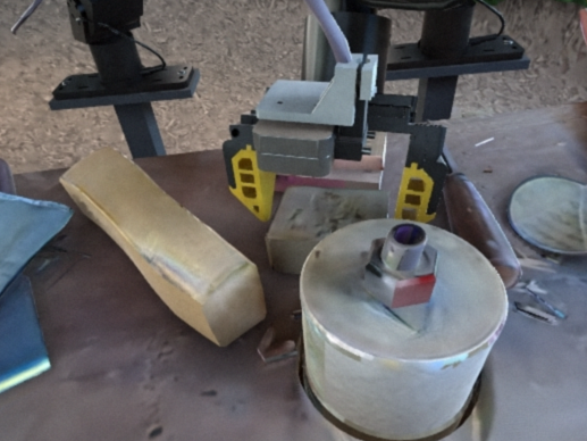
[INFO] distance between the small thin debris at (553, 305) and the yellow wooden bar at (107, 180): 0.341 m
[INFO] farther-by the flat teardrop-shaped plate at (535, 216) vs the small thin debris at (553, 305): 0.067 m
[INFO] farther item, the point at (300, 93) vs the yellow wooden bar at (107, 180): the yellow wooden bar at (107, 180)
[INFO] the point at (196, 304) z distance from camera: 0.254 m
[INFO] range to the point at (453, 251): 0.237 m
[INFO] farther target (the point at (241, 318), the point at (443, 44)): the point at (443, 44)
[INFO] the point at (162, 258) range from camera: 0.279 m
